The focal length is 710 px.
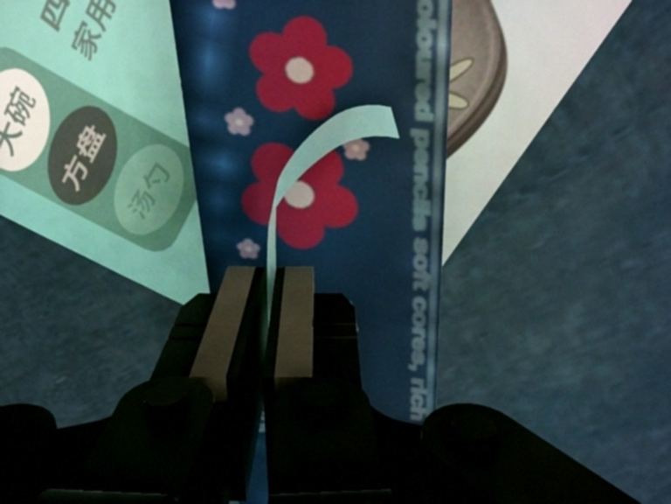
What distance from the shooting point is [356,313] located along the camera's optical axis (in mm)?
163

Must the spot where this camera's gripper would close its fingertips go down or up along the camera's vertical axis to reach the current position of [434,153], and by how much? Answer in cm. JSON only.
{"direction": "up", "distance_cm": 3.4}

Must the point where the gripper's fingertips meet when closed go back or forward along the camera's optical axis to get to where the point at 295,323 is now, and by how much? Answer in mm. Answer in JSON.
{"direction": "back", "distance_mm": 19}

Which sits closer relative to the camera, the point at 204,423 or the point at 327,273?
the point at 204,423

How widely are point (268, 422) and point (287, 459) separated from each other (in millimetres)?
20

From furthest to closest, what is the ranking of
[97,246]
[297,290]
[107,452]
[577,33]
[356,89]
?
[97,246] > [577,33] > [356,89] > [297,290] > [107,452]

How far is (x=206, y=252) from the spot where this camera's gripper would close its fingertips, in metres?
0.036

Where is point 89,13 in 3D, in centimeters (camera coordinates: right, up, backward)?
(-7.0, 6.8, -20.3)

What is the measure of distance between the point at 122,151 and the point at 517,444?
0.562 feet

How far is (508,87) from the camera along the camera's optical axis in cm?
21.1

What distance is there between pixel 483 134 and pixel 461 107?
0.011m

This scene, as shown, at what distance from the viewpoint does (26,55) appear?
8.23 inches

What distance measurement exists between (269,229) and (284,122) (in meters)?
0.032

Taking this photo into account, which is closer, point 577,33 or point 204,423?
point 204,423

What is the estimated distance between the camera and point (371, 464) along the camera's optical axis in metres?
0.080

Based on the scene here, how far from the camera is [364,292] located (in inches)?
6.32

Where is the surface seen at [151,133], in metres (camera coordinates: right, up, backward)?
(-0.056, 0.036, -0.218)

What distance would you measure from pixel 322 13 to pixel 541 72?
3.87 inches

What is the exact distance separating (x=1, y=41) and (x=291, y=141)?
0.115m

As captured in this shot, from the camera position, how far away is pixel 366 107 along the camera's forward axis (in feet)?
0.415

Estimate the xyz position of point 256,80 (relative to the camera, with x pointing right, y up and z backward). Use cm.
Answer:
(-1.5, 3.3, -14.0)

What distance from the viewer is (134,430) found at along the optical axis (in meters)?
0.085

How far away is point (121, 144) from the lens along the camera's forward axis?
0.219 metres

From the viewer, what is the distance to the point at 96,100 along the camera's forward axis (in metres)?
0.214

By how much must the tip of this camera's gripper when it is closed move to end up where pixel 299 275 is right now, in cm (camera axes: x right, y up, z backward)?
(0.5, 1.0, 0.4)

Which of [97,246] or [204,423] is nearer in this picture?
[204,423]

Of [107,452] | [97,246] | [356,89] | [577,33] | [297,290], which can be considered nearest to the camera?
[107,452]
